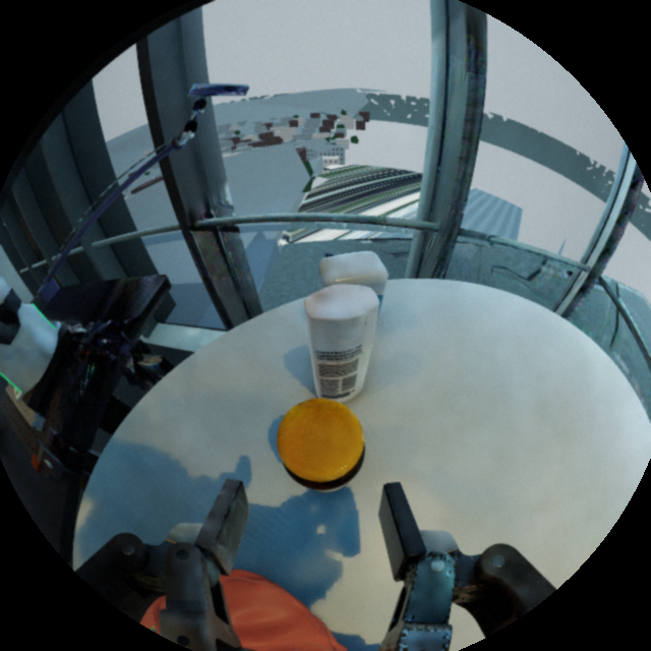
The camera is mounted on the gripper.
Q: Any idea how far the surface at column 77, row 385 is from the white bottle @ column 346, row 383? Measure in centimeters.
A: The distance separating the surface at column 77, row 385 and the white bottle @ column 346, row 383 is roughly 42.8 cm.
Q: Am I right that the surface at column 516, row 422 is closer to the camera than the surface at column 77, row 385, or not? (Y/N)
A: Y
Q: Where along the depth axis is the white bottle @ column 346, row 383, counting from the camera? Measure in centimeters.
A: The range from the camera to the white bottle @ column 346, row 383 is 19.3 cm.
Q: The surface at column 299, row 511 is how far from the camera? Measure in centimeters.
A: From where the picture was taken, the surface at column 299, row 511 is about 15.5 cm away.
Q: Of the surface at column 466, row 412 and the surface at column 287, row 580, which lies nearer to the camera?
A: Comparing the surface at column 466, row 412 with the surface at column 287, row 580, the nearer to the camera is the surface at column 287, row 580.
